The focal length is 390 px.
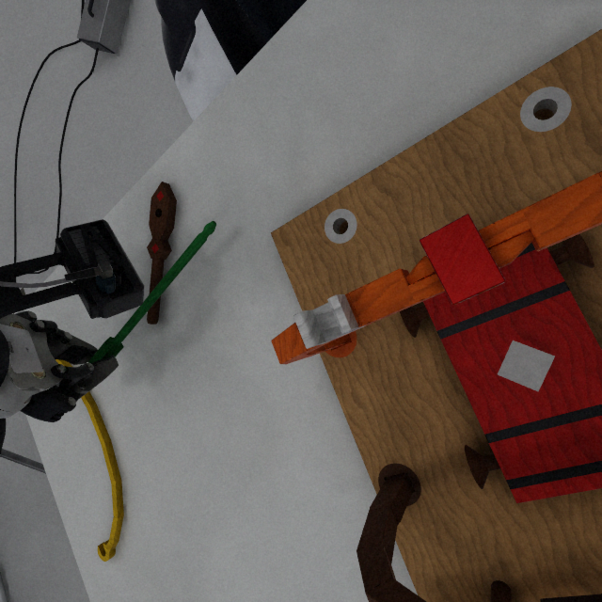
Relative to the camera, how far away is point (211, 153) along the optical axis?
1.160ft

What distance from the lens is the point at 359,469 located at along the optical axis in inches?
11.68

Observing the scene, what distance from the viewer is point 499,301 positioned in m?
0.20

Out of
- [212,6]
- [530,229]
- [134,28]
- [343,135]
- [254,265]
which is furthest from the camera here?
[134,28]

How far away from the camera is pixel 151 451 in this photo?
0.40 m

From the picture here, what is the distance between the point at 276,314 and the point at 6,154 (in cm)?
201.7

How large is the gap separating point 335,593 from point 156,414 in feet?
0.74

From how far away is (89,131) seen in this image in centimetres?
146.5

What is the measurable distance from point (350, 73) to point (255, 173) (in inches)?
4.19

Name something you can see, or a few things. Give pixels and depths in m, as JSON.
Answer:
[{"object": "curved brown beam", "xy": [371, 553], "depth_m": 0.175}, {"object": "post", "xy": [162, 200], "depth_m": 0.368}, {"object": "curved rod", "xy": [92, 408], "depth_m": 0.427}, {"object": "green rod", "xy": [114, 346], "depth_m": 0.364}, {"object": "red hollow block", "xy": [479, 275], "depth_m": 0.099}]

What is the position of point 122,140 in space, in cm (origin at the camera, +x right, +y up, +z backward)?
(-63.8, 57.4, -138.4)

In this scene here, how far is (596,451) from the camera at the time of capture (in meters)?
0.19

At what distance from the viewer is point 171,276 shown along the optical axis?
326 mm

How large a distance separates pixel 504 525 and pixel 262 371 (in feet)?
0.65

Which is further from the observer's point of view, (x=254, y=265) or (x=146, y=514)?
(x=146, y=514)

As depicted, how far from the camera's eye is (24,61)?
5.419 feet

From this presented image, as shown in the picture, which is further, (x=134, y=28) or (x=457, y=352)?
(x=134, y=28)

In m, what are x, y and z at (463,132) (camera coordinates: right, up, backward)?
(0.097, 0.101, -0.232)
